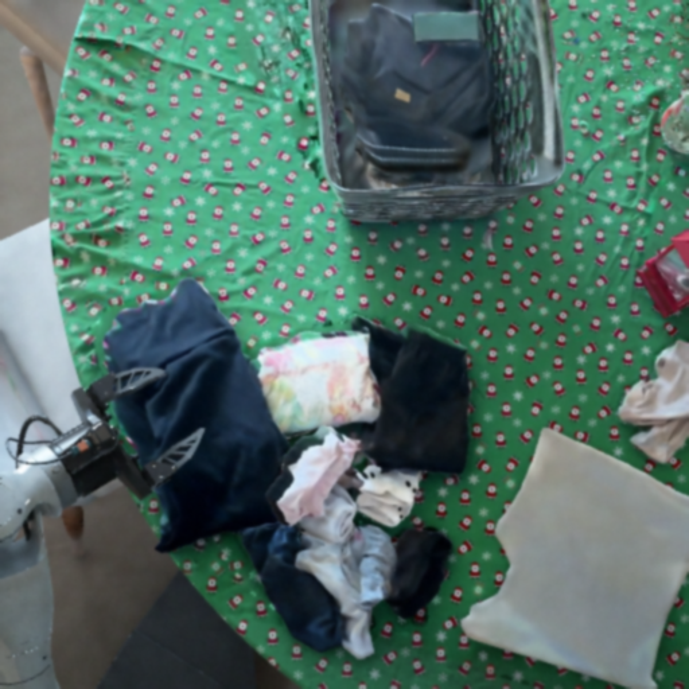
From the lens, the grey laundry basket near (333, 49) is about 1.94 meters away.
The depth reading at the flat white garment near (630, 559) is 1.83 meters.
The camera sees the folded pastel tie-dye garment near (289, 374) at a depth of 1.78 meters.
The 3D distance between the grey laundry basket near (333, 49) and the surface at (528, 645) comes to 0.91 meters.
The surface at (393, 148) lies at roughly 1.83 meters from the camera.
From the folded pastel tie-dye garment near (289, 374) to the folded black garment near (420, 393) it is 0.18 meters.
